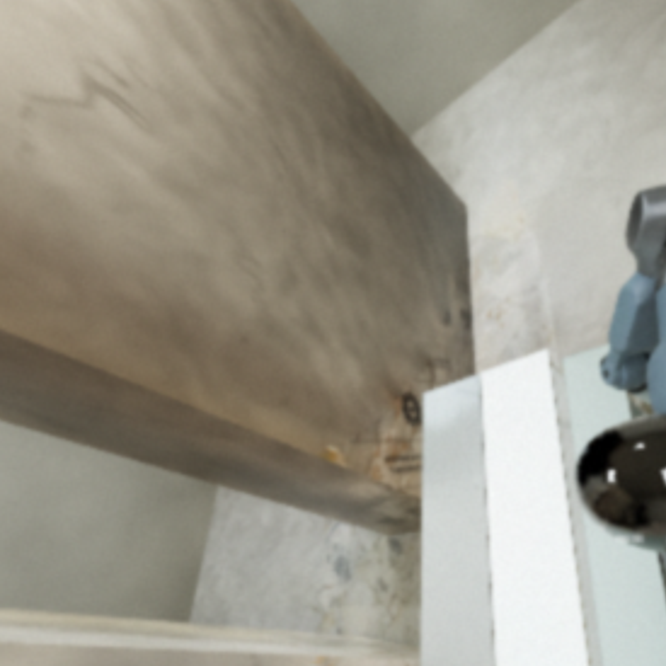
Query: Which is closest to the camera between point (560,376) and point (628,642)?
Result: point (628,642)
Query: Which is closest to the camera between point (618,492) and point (439,512)?
Result: point (618,492)
Query: Which is closest to the camera between point (483,587) and point (659,214)?
Result: point (659,214)
Query: Can you tell how far point (502,575) is from the camera in millimetres? Digits only.
Result: 1142
